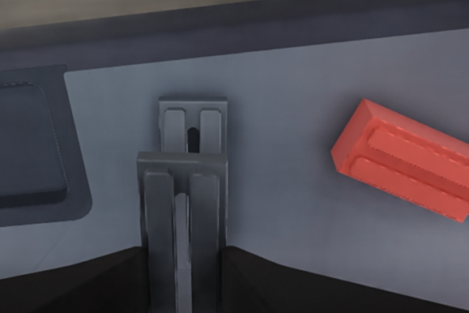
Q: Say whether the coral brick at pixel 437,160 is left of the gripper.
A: No
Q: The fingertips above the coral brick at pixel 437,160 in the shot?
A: No
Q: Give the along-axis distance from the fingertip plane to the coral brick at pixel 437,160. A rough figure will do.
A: 2 centimeters
